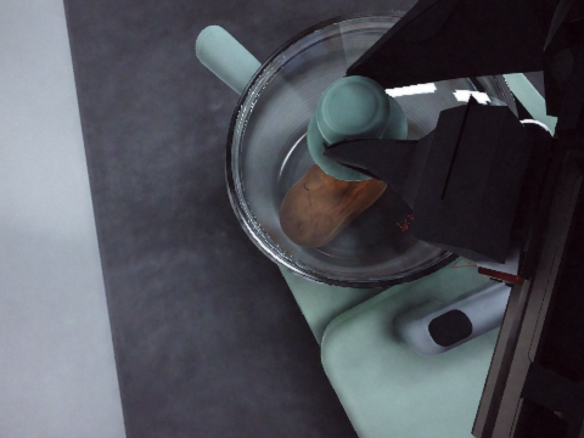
> How far is the surface at x=100, y=262 located from the surface at x=383, y=326?
36.0 centimetres
> How far is the surface at x=484, y=270 located from the surface at x=470, y=299?
12.3 centimetres
> How far is the surface at x=54, y=65 located from the green pot near x=240, y=71?
35.3 centimetres
> How far is the surface at x=534, y=5 located from the surface at x=168, y=316?
37.9 centimetres
